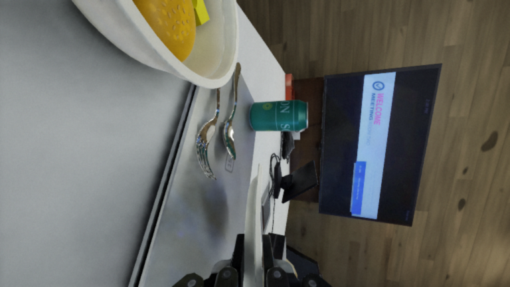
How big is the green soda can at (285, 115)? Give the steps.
Physical span ~ 11.9 cm
Endpoints: (249, 117), (308, 114)
Apparent span = sqrt((308 - 249)**2 + (117 - 114)**2) = 59 px
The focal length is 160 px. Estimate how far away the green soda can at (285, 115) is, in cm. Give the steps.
Distance = focal length * physical span / apparent span = 160 * 11.9 / 59 = 32.3 cm
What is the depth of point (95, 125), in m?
0.106
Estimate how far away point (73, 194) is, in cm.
9.6
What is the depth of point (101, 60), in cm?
10.8
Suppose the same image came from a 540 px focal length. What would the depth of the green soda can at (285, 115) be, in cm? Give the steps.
Distance = focal length * physical span / apparent span = 540 * 11.9 / 59 = 108.9 cm
